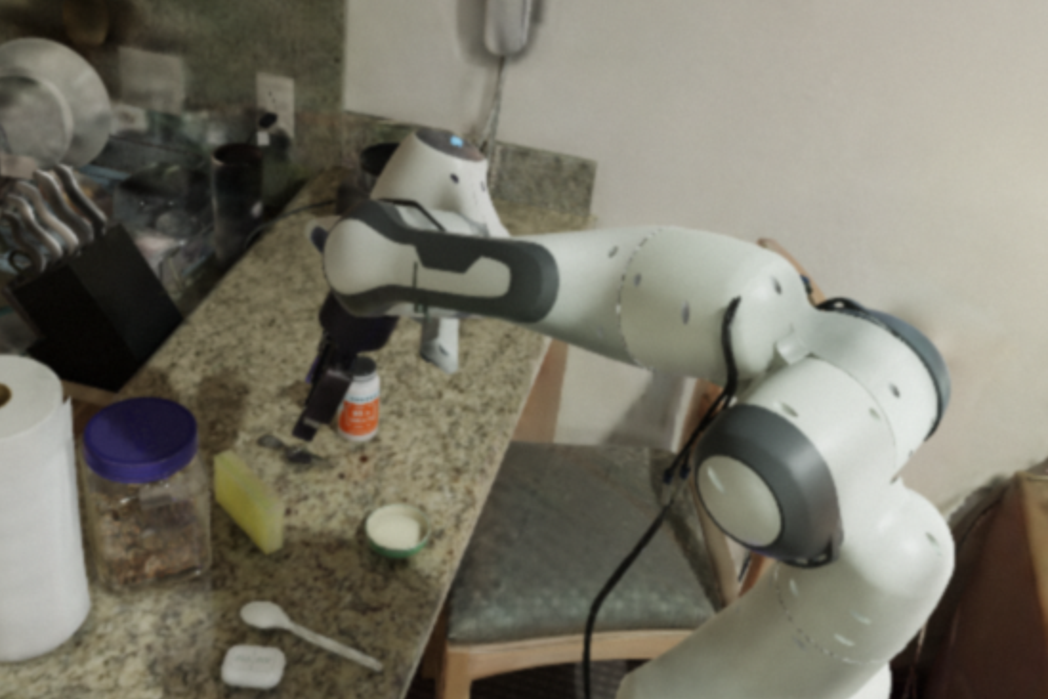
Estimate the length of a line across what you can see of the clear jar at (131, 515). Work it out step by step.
Real span ≈ 13.2 cm
Endpoints: (85, 518), (209, 512)
Apparent span = √((209 - 85)² + (518 - 512)²) = 124 px
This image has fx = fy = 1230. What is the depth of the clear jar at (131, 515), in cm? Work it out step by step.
Distance from the camera = focal length × real span / apparent span = 1230 × 13.2 / 124 = 130.9 cm
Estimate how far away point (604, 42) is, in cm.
200.2
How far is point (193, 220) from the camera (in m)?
2.04
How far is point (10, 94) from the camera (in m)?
2.05
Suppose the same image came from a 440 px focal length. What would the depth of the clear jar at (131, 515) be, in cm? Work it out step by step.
Distance from the camera = focal length × real span / apparent span = 440 × 13.2 / 124 = 46.8 cm
